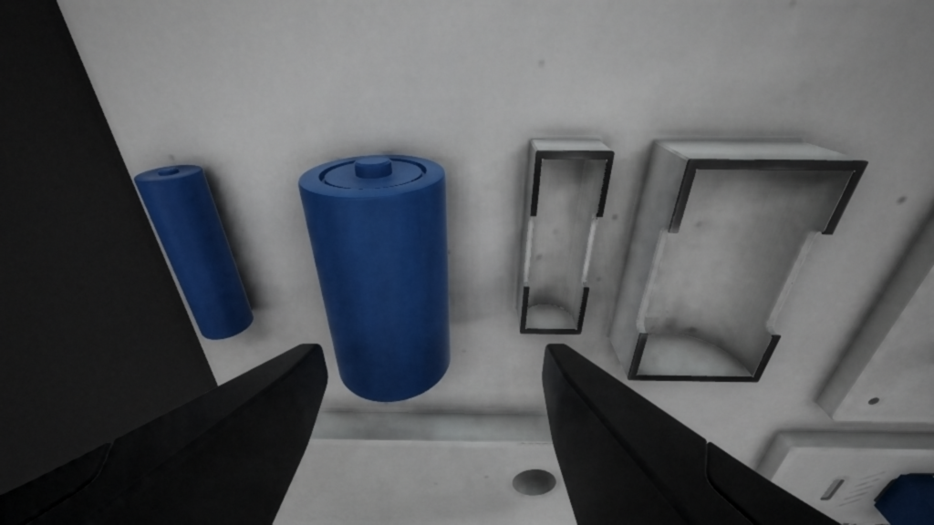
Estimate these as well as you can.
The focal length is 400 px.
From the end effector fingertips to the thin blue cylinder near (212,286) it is 72 mm.
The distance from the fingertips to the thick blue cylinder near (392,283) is 19 mm.
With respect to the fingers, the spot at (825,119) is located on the right.
